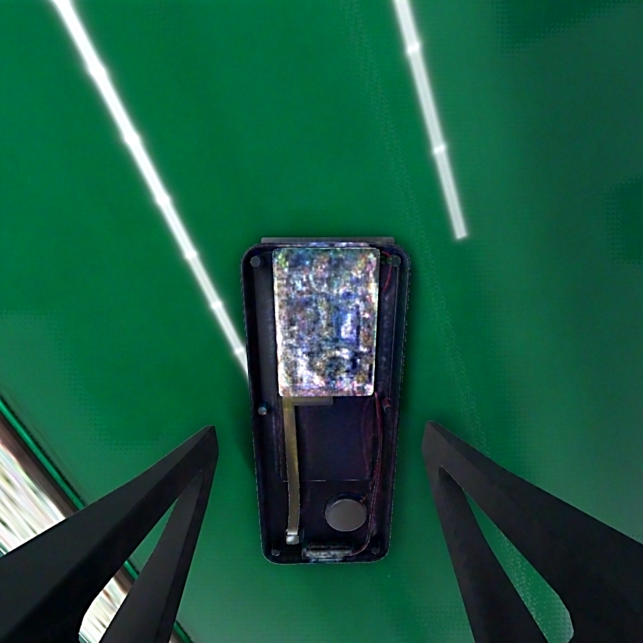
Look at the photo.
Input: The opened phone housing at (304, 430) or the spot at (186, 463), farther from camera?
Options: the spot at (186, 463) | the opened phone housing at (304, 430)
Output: the opened phone housing at (304, 430)
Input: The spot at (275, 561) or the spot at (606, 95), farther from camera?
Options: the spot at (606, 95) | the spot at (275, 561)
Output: the spot at (275, 561)
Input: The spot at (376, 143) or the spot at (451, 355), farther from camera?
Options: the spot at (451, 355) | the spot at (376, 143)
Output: the spot at (451, 355)
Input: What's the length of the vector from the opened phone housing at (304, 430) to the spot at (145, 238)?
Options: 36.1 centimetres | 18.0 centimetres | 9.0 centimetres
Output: 9.0 centimetres
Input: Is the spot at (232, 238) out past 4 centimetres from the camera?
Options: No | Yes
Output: Yes
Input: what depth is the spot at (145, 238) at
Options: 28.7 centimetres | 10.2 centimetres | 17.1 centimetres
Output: 10.2 centimetres
